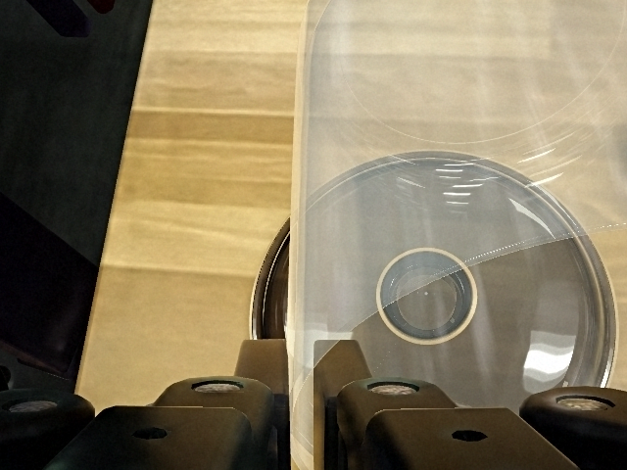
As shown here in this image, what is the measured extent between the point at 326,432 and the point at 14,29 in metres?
1.316

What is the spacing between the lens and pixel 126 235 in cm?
31.6

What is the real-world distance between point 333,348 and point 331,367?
13 millimetres

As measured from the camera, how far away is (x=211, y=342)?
29.8 cm

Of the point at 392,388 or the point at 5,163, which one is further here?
the point at 5,163

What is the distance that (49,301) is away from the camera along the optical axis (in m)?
0.592

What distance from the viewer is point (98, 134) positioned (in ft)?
3.910

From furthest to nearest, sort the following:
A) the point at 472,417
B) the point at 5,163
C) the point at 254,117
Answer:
the point at 5,163 > the point at 254,117 > the point at 472,417

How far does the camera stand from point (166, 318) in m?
0.303

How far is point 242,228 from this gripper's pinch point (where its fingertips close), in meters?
0.182

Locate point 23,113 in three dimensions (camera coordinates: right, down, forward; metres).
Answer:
(-0.436, -0.183, 1.222)

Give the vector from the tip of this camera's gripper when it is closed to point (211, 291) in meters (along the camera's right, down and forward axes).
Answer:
(-0.036, -0.006, 0.172)

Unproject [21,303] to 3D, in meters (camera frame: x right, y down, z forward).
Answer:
(-0.200, 0.047, 0.556)

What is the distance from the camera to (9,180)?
1.188 m

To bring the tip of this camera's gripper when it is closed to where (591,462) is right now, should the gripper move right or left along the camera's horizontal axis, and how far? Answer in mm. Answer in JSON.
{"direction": "right", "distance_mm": 27}

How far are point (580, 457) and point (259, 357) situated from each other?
0.051 metres

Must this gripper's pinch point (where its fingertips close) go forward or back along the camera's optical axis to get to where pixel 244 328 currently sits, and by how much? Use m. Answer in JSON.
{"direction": "forward", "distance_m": 0.165}

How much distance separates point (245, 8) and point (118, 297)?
131 millimetres

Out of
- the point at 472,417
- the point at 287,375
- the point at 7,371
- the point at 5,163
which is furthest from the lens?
the point at 5,163

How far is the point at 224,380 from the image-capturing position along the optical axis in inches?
3.50

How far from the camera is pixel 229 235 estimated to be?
310mm

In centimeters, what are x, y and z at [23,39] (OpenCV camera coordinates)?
(-45.2, -30.4, 126.6)

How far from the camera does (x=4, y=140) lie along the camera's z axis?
1211 millimetres

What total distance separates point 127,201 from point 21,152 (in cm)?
95.6

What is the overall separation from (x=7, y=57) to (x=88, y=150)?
224mm

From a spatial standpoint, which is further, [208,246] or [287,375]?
[208,246]

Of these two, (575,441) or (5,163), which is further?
(5,163)
